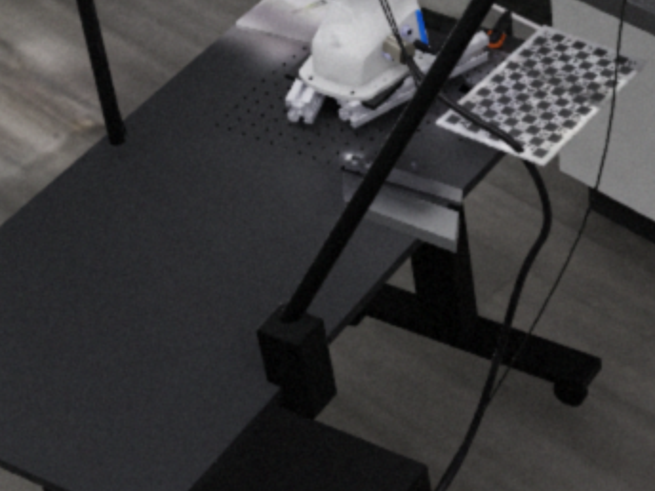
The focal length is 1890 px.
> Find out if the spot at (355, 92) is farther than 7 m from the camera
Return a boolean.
False
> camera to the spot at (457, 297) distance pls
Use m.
Roughly 3.36 m.
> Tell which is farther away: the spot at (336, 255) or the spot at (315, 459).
The spot at (315, 459).
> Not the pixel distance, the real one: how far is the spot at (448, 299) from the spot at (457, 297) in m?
Roughly 0.02 m.
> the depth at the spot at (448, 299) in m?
Roughly 3.38 m.
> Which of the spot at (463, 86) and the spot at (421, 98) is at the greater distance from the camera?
The spot at (463, 86).
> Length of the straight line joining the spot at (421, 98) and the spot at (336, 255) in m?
Roughly 0.25 m.
